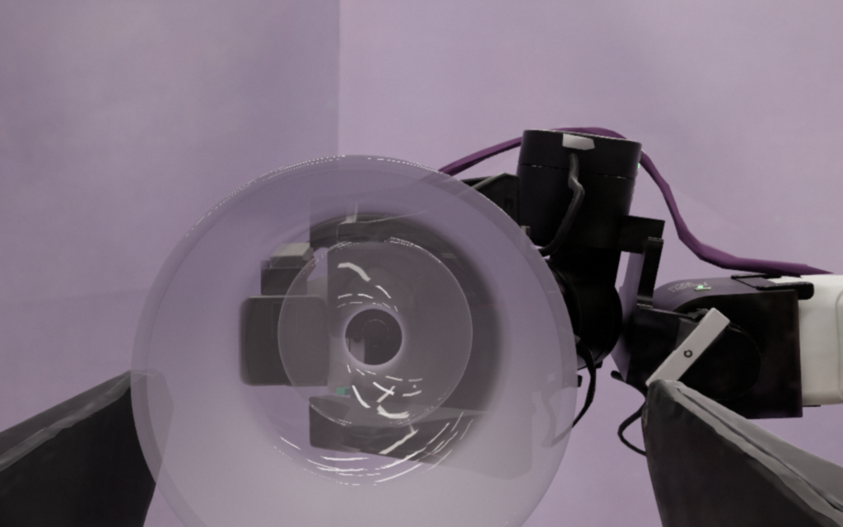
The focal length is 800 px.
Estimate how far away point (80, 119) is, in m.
0.70
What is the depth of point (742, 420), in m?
0.12
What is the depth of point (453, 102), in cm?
92.6
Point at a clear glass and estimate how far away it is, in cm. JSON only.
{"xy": [365, 386], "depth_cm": 19.7}
